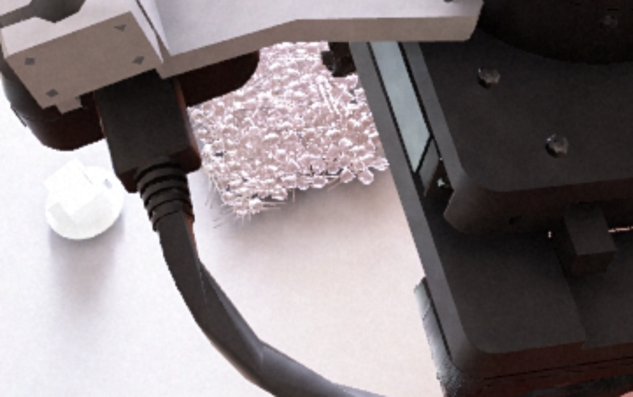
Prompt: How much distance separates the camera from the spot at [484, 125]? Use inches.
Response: 12.0 inches

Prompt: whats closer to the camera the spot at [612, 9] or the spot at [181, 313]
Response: the spot at [612, 9]

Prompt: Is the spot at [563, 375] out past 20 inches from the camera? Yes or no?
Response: no

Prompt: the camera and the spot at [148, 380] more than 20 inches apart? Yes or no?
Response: yes

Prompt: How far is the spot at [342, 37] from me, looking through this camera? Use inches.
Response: 12.0 inches

